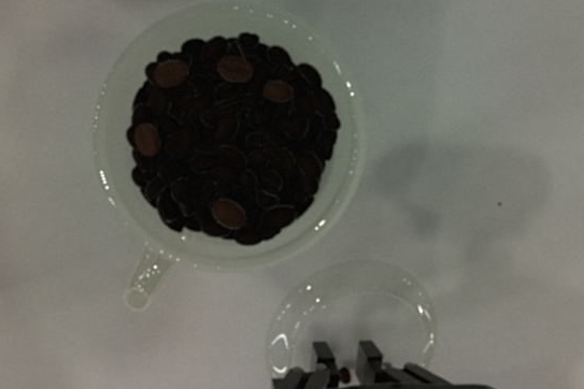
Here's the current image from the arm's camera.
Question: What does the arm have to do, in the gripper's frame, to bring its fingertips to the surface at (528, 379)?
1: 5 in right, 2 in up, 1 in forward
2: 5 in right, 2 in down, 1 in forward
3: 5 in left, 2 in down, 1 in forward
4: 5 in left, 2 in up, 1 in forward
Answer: 2

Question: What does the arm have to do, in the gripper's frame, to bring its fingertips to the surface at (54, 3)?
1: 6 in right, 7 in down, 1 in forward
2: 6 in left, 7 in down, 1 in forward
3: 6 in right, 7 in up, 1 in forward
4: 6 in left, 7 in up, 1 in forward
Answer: 4

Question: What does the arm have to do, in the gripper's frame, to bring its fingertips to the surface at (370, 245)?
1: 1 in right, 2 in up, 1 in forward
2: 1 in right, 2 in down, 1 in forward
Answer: 1

